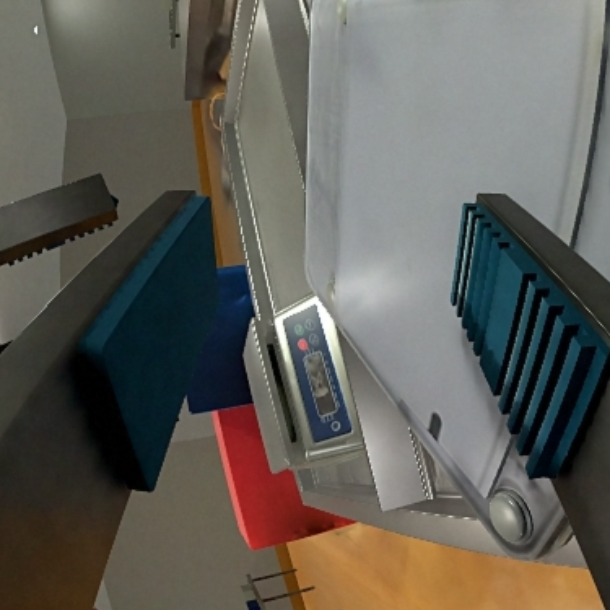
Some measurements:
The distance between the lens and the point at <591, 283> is 4.7 centimetres.
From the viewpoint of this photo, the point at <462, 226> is 7.8 centimetres away.
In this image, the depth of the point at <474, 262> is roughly 7.2 centimetres.
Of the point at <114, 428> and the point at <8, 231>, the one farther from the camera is the point at <8, 231>.
